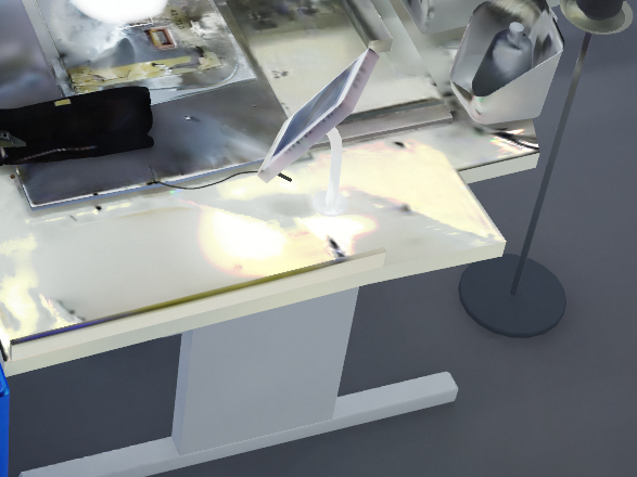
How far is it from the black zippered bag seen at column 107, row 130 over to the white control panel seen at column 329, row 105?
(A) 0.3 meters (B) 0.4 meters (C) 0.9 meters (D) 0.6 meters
(B) 0.4 meters
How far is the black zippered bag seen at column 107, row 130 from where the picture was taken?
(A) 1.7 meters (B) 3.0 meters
(B) 3.0 meters
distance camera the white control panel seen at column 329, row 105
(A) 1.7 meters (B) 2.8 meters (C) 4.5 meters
(B) 2.8 meters
